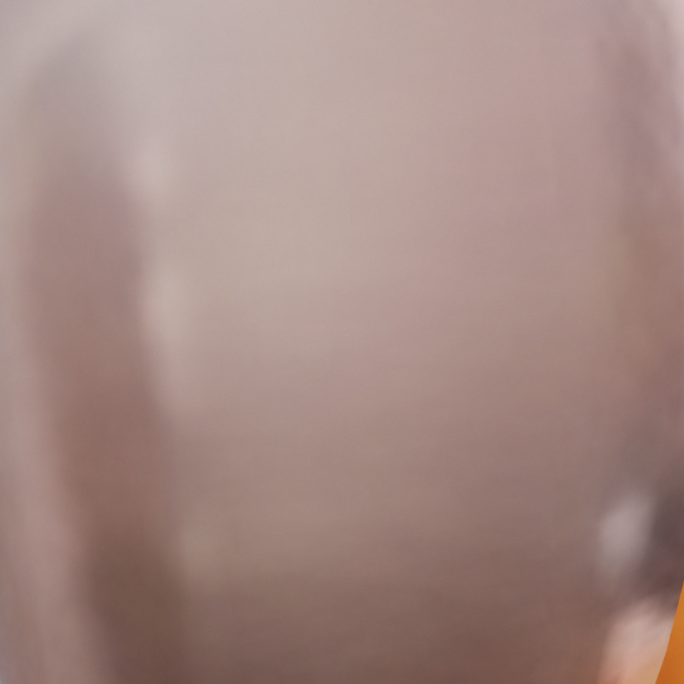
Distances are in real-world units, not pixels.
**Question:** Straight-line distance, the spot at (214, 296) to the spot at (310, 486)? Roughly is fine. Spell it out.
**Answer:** One centimetre.

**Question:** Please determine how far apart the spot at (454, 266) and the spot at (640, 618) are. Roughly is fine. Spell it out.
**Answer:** Three centimetres.

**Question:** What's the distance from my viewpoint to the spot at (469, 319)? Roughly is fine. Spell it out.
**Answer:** Five centimetres.

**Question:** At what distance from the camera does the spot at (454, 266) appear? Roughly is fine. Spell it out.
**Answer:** Five centimetres.

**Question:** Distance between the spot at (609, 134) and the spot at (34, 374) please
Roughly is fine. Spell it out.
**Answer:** Three centimetres.

